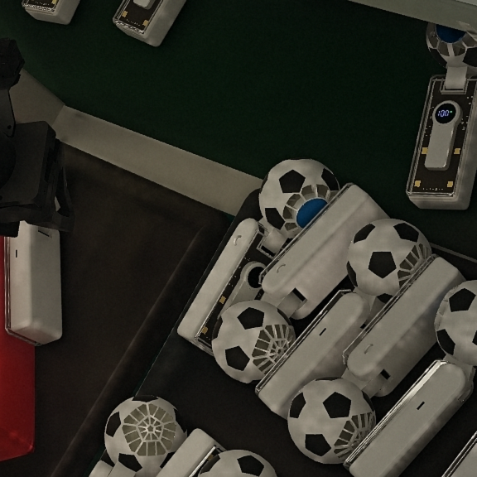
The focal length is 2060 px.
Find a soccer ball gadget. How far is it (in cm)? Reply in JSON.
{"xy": [337, 404], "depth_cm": 148.8}
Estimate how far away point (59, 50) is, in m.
1.900
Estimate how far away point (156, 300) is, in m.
1.695
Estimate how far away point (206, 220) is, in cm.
169.2
